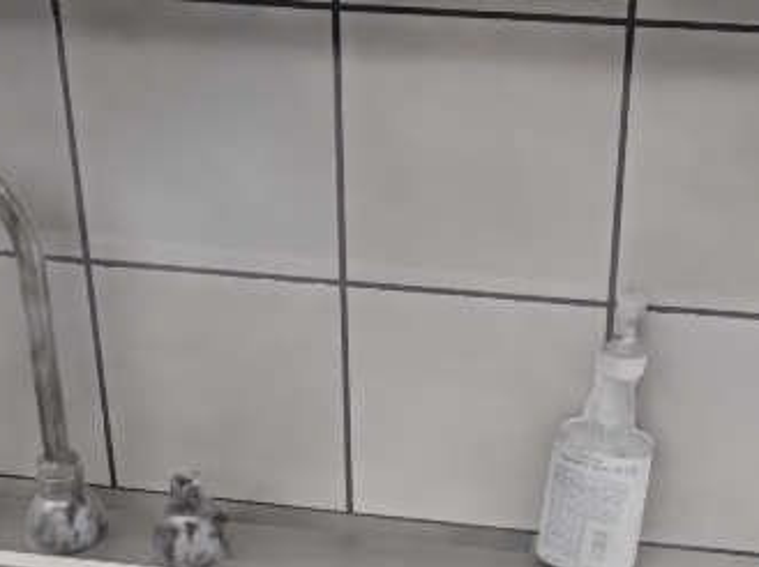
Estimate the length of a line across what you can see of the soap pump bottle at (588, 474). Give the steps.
Real span ≈ 7.2 cm
Endpoints: (549, 468), (645, 484)
Span in the image = sqrt((645 - 549)^2 + (484 - 468)^2) = 97 px
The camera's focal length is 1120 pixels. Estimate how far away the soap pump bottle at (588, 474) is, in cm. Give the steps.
Depth = focal length * real span / span in the image = 1120 * 7.2 / 97 = 83.1 cm
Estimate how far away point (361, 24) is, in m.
0.769
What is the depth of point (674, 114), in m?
0.765
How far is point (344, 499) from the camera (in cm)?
91.4
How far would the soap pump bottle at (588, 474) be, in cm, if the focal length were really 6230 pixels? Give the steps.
Depth = focal length * real span / span in the image = 6230 * 7.2 / 97 = 462.4 cm
